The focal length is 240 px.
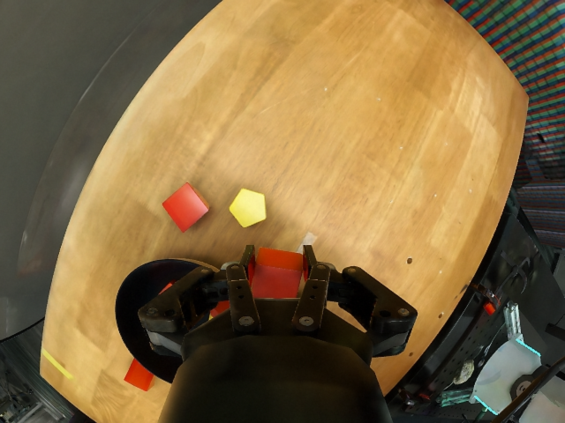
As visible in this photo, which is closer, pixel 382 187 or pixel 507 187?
pixel 382 187

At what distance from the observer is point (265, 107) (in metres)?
0.283

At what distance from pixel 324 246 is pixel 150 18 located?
65.4 centimetres

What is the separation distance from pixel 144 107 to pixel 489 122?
1.865ft

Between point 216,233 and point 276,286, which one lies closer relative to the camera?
point 276,286

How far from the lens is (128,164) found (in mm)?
273

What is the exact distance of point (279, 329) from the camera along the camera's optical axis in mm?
98

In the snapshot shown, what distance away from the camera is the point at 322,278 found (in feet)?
0.442

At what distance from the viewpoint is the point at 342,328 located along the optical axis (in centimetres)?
9.7

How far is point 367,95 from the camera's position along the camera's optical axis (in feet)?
0.960

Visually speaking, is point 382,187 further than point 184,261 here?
Yes

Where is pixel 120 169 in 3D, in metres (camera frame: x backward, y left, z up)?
(-0.272, 0.216, 0.056)

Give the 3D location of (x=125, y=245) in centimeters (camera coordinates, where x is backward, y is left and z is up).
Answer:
(-27.8, 21.0, -4.6)

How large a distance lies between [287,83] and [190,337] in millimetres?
296

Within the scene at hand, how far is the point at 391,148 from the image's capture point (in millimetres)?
299

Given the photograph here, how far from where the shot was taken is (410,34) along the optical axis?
0.293 m

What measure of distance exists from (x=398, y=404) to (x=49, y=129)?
955 mm
